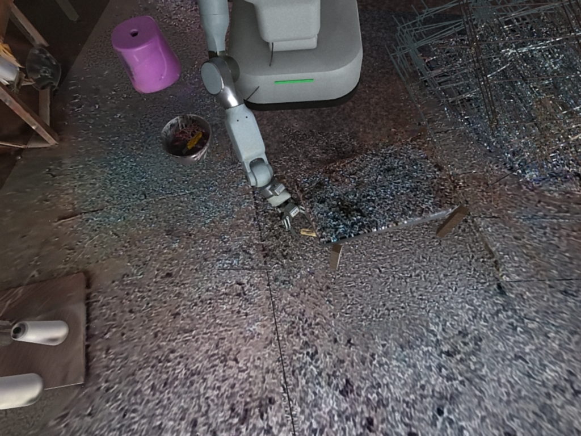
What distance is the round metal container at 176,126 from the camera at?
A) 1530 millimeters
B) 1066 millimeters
A) 1530 millimeters

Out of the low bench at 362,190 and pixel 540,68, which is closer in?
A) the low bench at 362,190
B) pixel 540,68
A) the low bench at 362,190

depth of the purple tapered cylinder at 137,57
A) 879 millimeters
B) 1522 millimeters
B) 1522 millimeters

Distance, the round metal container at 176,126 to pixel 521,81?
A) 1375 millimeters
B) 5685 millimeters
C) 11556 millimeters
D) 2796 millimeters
A) 1375 millimeters

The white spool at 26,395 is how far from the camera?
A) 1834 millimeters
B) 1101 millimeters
B) 1101 millimeters

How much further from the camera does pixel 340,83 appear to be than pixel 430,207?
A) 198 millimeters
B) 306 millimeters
B) 306 millimeters

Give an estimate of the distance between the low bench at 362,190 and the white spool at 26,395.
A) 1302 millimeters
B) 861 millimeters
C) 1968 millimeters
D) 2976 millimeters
A) 1302 millimeters

